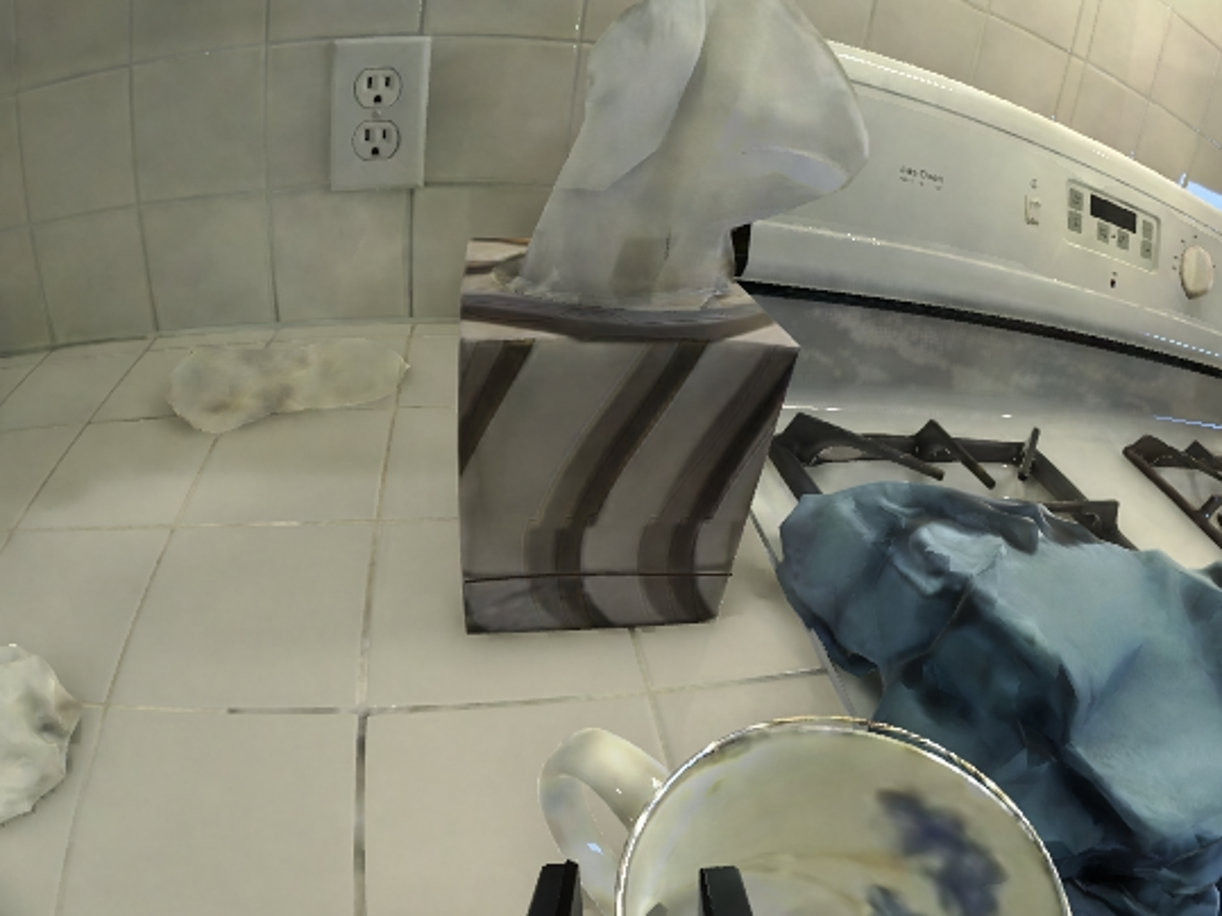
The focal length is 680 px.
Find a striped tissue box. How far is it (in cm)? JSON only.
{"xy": [642, 409], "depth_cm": 21.7}
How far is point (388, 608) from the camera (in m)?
0.272
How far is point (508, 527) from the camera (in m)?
0.239
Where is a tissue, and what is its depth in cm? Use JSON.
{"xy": [697, 89], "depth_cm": 17.0}
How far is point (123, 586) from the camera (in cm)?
24.9
